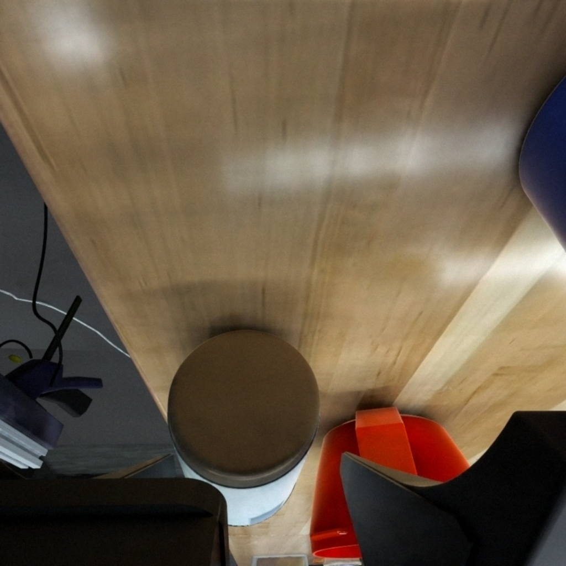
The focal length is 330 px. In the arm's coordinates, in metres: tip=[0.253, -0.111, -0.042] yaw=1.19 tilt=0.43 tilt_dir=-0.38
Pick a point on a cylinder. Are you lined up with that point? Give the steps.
Cylinder: pixel (256, 389)
Where the gripper would land: (261, 356)
Error right in the image ≈ -0.002 m
Error up in the image ≈ 0.023 m (measured in the arm's xy plane; from this camera angle, the point appears below the landing spot)
Image right, in the arm's axes = (cos(yaw), sin(yaw)) = (cos(1.19), sin(1.19)) = (0.372, 0.928)
Image up, in the arm's axes = (-sin(yaw), cos(yaw)) = (-0.928, 0.372)
Move = error right × image right + error up × image up = -0.002 × (0.372, 0.928) + 0.023 × (-0.928, 0.372) = (-0.022, 0.007) m
Target = tip + move = (0.253, -0.111) + (-0.022, 0.007) = (0.231, -0.104) m
Distance to move = √((-0.022)² + 0.007²) = 0.023 m
Lined up (within 0.02 m)? 0.023 ≥ 0.02, so no
